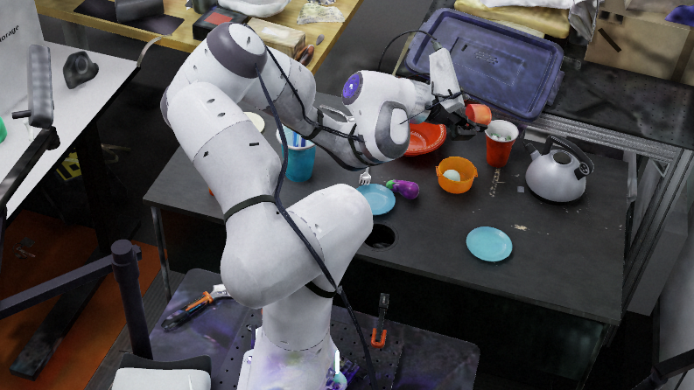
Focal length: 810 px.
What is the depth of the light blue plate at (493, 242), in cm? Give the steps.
Real size: about 9.9 cm
Opposite edges: (466, 243), (511, 243)
Size in the image = 511 - 466 = 45 px
Distance = focal length * real size / size in the image = 810 * 9.9 / 45 = 178.2 cm
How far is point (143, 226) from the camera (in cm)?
273.5
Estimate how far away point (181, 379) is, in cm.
135.8
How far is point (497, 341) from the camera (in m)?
1.791
